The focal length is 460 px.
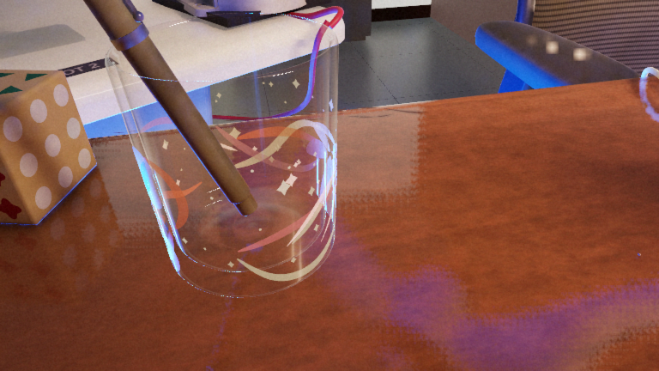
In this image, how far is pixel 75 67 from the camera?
46.9 cm

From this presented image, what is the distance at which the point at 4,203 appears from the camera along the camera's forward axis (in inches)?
8.52

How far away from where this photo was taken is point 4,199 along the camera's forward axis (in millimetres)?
215

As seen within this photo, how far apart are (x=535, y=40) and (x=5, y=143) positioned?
629 mm

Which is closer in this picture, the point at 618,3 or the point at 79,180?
the point at 79,180

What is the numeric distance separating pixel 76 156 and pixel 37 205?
3.8 centimetres

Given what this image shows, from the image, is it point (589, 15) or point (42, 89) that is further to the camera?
point (589, 15)

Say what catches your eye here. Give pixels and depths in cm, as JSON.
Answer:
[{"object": "glass cup", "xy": [245, 221], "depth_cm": 15.8}]

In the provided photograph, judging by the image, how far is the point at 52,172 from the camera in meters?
0.23

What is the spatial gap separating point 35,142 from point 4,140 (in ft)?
0.06

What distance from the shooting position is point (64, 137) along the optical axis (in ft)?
0.79

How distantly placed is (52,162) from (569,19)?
0.89 m

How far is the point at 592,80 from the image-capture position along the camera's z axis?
0.51 metres

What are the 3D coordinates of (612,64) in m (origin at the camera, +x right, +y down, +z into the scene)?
(0.334, -0.142, 0.546)

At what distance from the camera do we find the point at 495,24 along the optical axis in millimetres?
711

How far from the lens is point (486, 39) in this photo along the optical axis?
0.69 m

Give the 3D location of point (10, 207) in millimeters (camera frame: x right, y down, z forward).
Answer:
(-150, 10, 217)

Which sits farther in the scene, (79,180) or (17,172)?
(79,180)
